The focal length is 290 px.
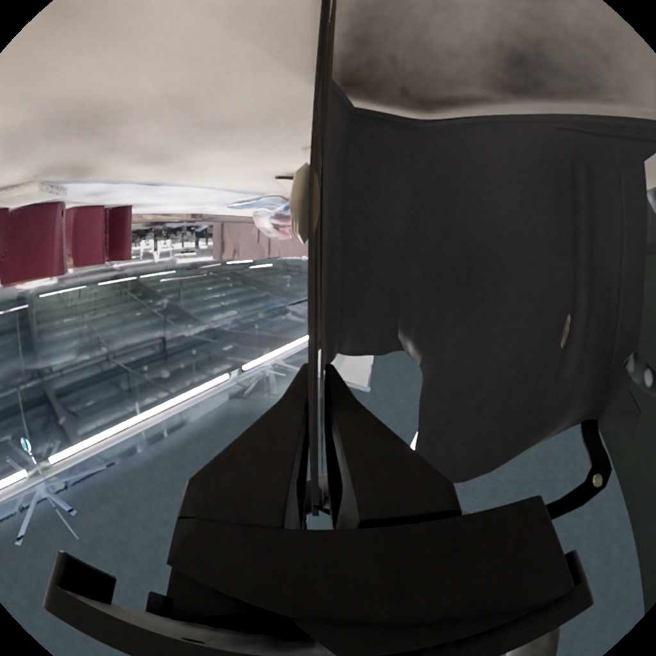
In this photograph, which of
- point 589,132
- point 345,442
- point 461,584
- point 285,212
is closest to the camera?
point 461,584

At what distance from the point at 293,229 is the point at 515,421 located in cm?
12.4

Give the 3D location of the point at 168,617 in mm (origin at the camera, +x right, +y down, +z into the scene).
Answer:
(-47, 86, 47)

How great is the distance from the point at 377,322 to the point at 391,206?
8.9 cm

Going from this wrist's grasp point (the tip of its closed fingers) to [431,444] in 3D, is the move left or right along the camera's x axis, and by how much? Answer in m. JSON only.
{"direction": "right", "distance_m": 0.046}

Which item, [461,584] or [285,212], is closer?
[461,584]

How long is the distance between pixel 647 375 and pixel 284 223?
1098mm

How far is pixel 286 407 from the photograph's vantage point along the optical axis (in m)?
0.077

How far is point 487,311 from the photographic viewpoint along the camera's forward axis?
0.473 ft

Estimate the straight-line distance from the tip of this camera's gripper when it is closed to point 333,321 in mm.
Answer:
99

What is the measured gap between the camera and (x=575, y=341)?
126mm

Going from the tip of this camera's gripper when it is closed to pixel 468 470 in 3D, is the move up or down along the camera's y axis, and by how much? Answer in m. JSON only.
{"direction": "down", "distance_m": 0.036}

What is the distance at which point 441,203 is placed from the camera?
0.625 ft

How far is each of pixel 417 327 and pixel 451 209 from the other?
0.291 feet

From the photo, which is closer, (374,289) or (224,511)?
(224,511)

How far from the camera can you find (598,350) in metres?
0.137

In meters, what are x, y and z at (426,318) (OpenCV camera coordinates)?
(0.066, -0.006, 0.190)

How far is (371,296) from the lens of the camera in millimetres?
220

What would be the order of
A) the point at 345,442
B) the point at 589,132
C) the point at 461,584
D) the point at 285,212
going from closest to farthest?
the point at 461,584 → the point at 345,442 → the point at 589,132 → the point at 285,212

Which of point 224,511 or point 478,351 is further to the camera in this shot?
point 478,351

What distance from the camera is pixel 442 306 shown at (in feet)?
0.593

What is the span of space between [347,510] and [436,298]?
16.1 cm

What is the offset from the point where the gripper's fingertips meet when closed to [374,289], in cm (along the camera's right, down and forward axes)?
(3.9, -4.8, 10.0)

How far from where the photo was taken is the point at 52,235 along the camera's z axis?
54.3 centimetres

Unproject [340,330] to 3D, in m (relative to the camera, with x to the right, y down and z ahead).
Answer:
(0.010, 0.002, 0.226)

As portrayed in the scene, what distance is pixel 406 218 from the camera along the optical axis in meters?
0.212

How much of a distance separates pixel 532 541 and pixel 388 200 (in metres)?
0.217
